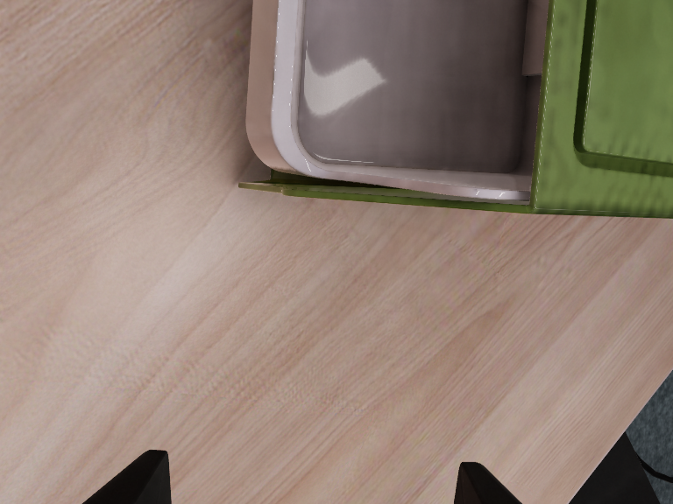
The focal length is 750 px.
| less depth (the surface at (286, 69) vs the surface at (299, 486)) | the surface at (286, 69) |
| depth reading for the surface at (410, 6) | 287 mm |
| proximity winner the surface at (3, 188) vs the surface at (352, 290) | the surface at (3, 188) |
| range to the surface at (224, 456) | 281 mm |
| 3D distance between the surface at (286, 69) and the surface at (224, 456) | 150 mm |
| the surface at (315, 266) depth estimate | 293 mm |
